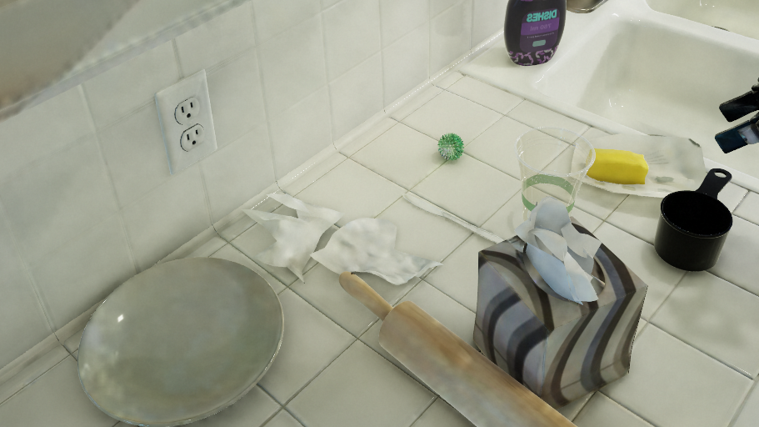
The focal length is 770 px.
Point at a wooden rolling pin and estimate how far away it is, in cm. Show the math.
Position in the image: (431, 359)
Endpoints: (430, 387), (465, 342)
Size in the image = √((465 - 430)² + (387 - 342)²) = 57 px
Physical size ≈ 5.6 cm
Distance from the camera = focal length · physical size / size in the image = 770 · 5.6 / 57 = 75.6 cm
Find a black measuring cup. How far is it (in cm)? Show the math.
Position in the image: (693, 246)
Endpoints: (686, 270), (702, 181)
Size in the image = √((702 - 686)² + (270 - 181)²) = 90 px
Physical size ≈ 11.0 cm
Distance from the camera = focal length · physical size / size in the image = 770 · 11.0 / 90 = 94.1 cm
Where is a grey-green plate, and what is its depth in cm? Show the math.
Position in the image: (195, 366)
Endpoints: (84, 389), (276, 293)
Size in the image = √((276 - 84)² + (389 - 293)²) = 215 px
Physical size ≈ 21.9 cm
Distance from the camera = focal length · physical size / size in the image = 770 · 21.9 / 215 = 78.4 cm
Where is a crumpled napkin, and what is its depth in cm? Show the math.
Position in the image: (304, 239)
Endpoints: (245, 209), (316, 244)
Size in the image = √((316 - 245)² + (244 - 209)²) = 79 px
Physical size ≈ 10.1 cm
Distance from the camera = focal length · physical size / size in the image = 770 · 10.1 / 79 = 98.4 cm
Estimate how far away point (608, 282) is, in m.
0.709
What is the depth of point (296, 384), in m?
0.797
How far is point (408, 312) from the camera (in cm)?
79.2
